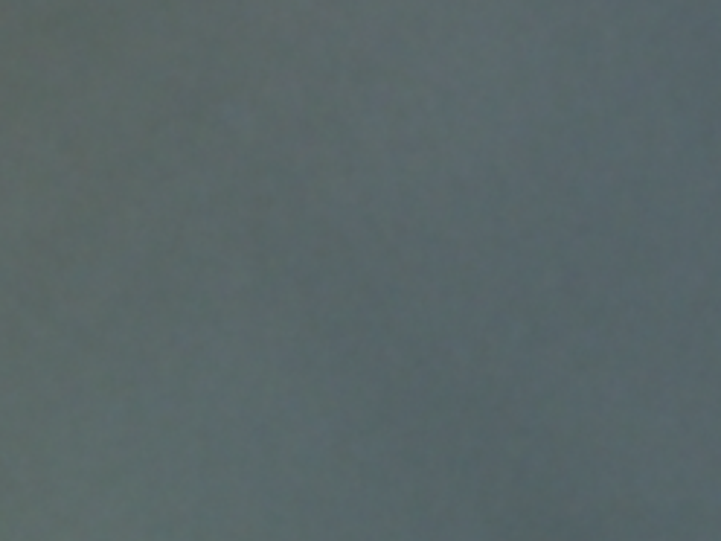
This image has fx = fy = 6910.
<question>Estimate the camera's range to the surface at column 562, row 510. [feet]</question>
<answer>11.3 ft</answer>
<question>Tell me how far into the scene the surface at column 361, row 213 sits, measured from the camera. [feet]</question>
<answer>10.9 ft</answer>
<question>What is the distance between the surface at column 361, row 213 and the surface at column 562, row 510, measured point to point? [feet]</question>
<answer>0.7 ft</answer>
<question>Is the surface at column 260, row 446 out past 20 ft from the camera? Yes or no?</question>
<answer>no</answer>
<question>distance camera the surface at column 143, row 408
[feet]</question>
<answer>10.8 ft</answer>
